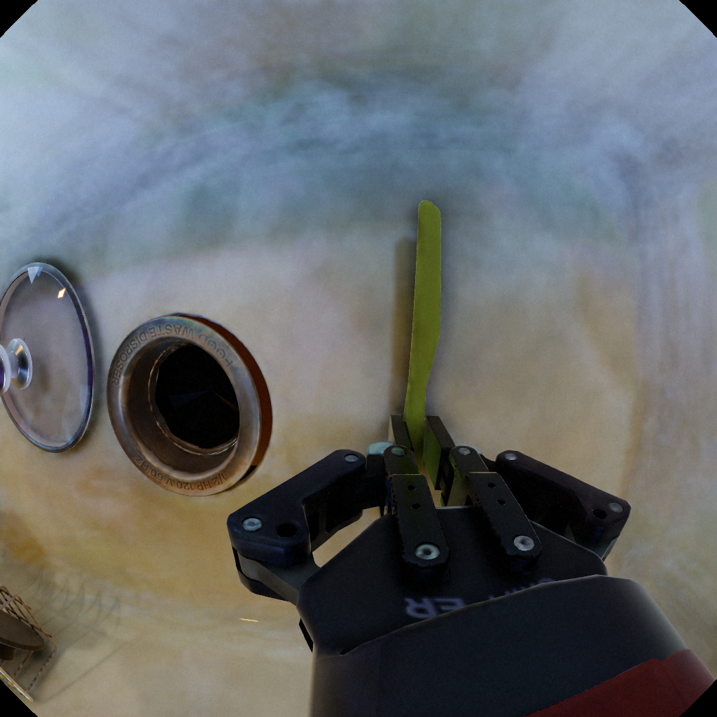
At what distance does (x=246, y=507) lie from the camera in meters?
0.084

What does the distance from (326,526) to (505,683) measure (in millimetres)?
95

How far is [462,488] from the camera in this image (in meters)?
0.104

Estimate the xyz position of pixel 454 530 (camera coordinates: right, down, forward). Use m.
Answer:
(0.027, 0.049, 0.083)

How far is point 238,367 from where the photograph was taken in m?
0.174

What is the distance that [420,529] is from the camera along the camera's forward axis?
7.4cm

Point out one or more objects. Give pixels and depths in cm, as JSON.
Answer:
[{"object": "sink drain", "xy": [171, 389], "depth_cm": 22.6}, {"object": "yellow-green knife", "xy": [426, 232], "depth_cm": 14.1}, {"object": "glass pot lid", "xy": [54, 328], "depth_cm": 15.4}]

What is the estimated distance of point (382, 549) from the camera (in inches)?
2.98

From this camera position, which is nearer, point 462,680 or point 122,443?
point 462,680

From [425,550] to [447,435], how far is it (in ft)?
0.266

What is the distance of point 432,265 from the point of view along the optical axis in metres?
0.145

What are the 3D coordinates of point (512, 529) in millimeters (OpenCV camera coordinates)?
(40, 45, 72)

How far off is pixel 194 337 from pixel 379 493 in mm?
131

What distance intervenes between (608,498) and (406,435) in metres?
0.089

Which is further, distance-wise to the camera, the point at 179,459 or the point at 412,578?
the point at 179,459

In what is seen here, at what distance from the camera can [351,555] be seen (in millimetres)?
73

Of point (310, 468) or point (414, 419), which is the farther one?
point (414, 419)

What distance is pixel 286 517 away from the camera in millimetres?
82
